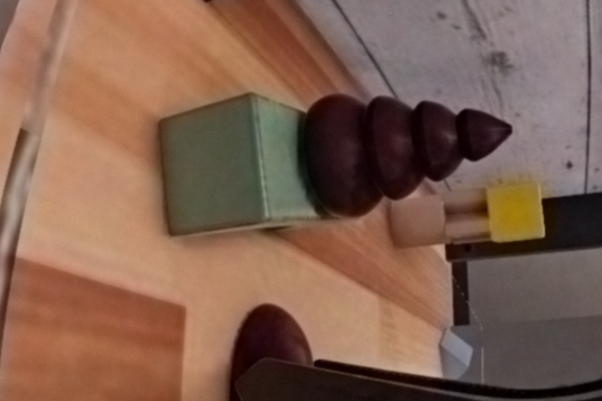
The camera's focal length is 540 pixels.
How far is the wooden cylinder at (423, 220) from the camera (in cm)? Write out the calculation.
Physical size: about 3.0 cm
Endpoints: (391, 225), (445, 218)
Size in pixels = sqrt((445 - 391)^2 + (225 - 218)^2) = 54 px
Depth = focal length * physical size / size in pixels = 540 * 3.0 / 54 = 30.0 cm
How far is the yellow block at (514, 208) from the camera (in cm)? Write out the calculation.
Physical size: about 3.0 cm
Endpoints: (512, 183), (518, 240)
Size in pixels = sqrt((518 - 512)^2 + (240 - 183)^2) = 57 px
Depth = focal length * physical size / size in pixels = 540 * 3.0 / 57 = 28.4 cm
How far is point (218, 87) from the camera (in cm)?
15.3
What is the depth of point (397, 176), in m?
0.128
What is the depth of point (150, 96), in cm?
12.5
